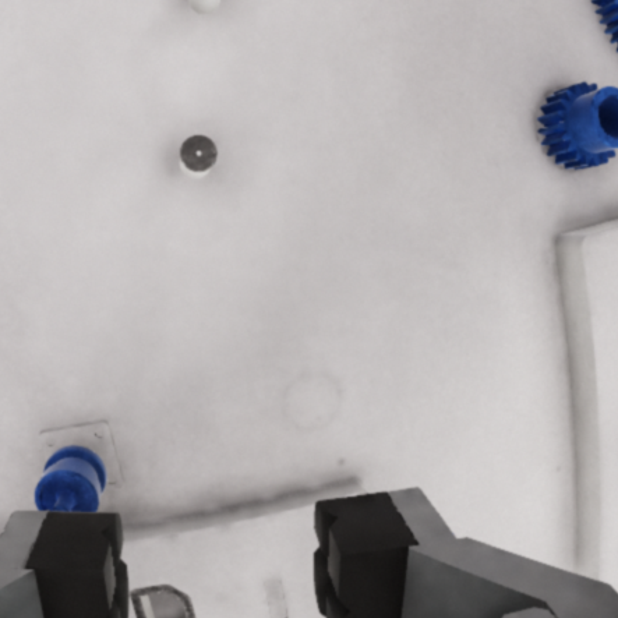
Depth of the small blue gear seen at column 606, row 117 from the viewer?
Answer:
It's roughly 15.5 cm from the lens.
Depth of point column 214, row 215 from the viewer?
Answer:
It's roughly 14.8 cm from the lens.
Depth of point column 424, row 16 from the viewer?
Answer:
It's roughly 15.3 cm from the lens.
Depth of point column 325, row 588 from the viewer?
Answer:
It's roughly 8.5 cm from the lens.
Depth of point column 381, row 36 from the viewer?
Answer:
It's roughly 15.1 cm from the lens.
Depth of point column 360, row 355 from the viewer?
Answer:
It's roughly 15.9 cm from the lens.
